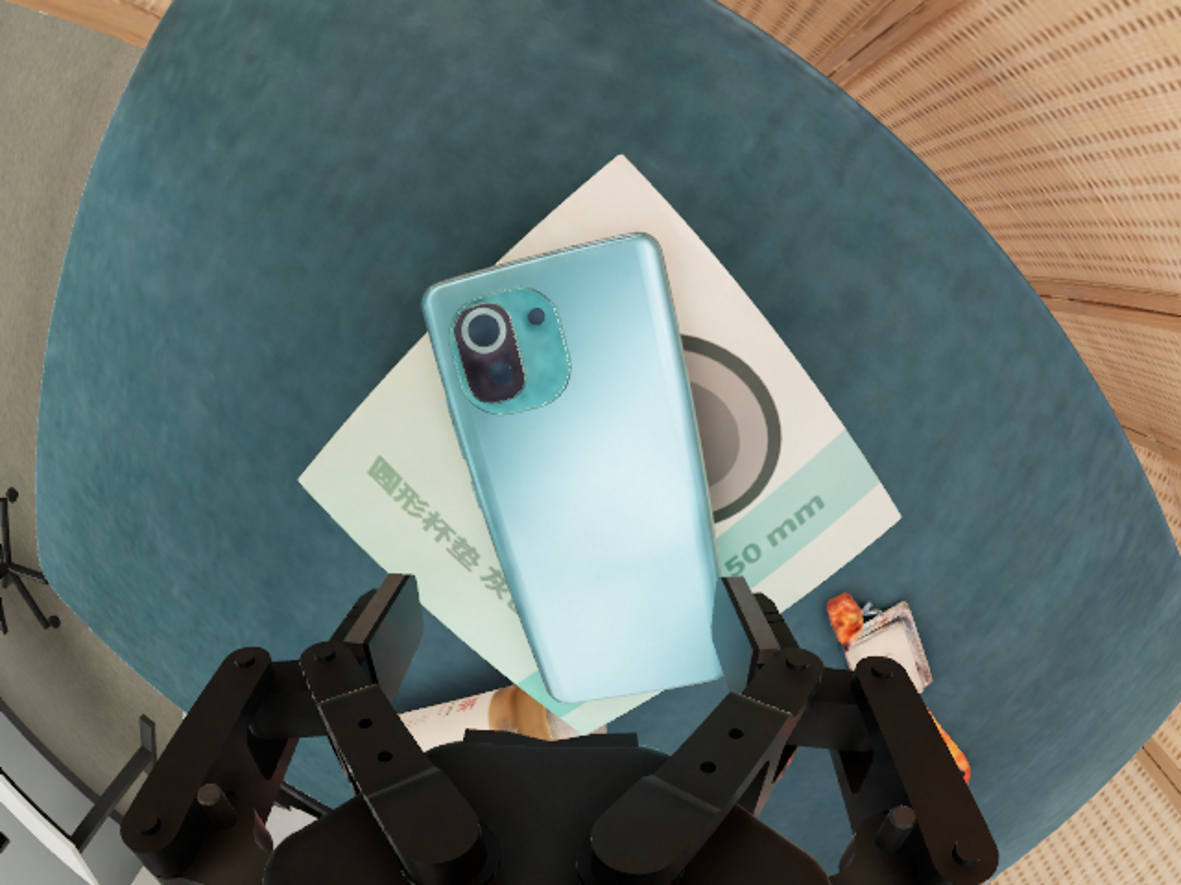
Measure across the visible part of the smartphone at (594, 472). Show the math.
Actual size: about 7.3 cm
Opposite edges: (476, 499), (700, 449)
Apparent size = sqrt((700 - 476)^2 + (499 - 449)^2) = 230 px
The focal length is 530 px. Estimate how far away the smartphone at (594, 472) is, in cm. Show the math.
Depth = focal length * actual size / apparent size = 530 * 7.3 / 230 = 16.8 cm
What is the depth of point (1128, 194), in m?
0.331
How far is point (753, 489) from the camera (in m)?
0.174
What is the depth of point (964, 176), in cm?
59.4
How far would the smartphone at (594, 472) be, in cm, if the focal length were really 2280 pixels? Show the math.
Depth = focal length * actual size / apparent size = 2280 * 7.3 / 230 = 72.4 cm
